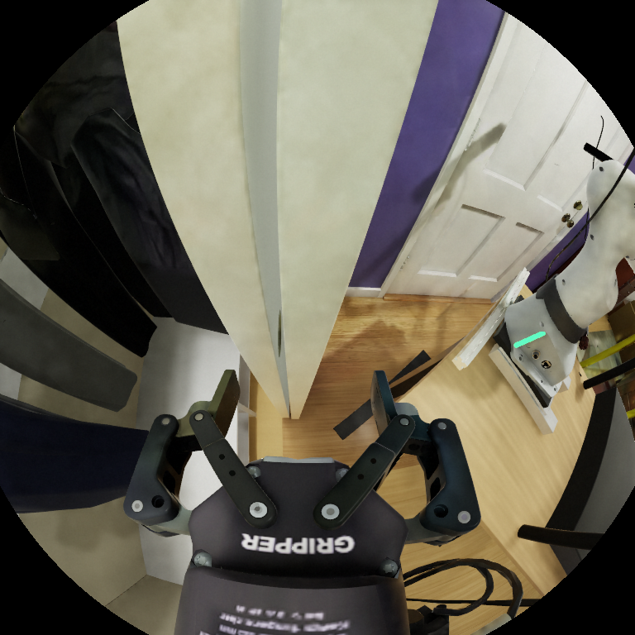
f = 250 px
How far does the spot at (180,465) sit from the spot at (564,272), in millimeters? 546 millimeters.
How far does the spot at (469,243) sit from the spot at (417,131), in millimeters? 704 millimeters.
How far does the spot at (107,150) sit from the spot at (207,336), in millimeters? 700 millimeters.
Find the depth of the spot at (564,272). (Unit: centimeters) 26.8 centimeters.
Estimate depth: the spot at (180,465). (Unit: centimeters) 10.0 centimeters.
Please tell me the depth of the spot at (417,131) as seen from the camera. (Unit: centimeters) 58.5 centimeters.
